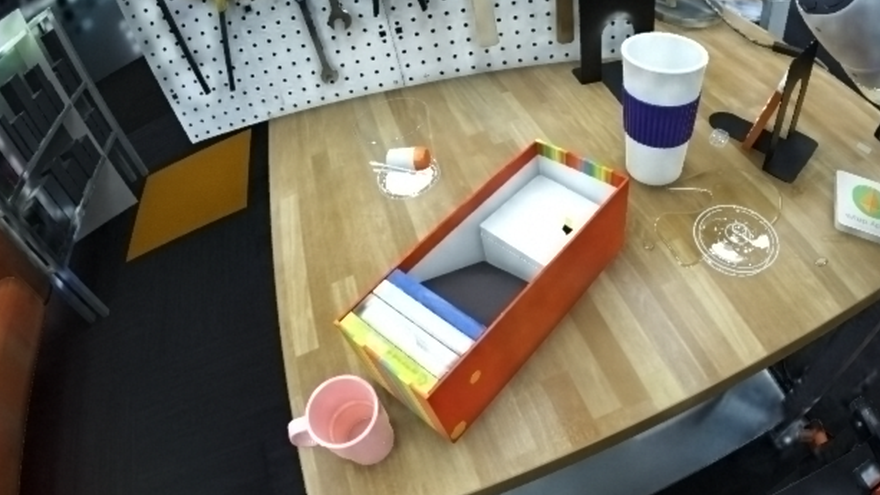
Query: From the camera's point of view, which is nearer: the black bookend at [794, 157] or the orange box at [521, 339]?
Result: The orange box
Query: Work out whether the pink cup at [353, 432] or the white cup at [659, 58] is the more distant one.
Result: The white cup
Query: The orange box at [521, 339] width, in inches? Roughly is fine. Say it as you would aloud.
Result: Six inches
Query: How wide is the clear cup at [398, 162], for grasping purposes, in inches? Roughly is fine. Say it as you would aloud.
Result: Three inches
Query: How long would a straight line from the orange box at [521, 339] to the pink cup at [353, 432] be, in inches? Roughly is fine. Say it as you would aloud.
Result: Six inches
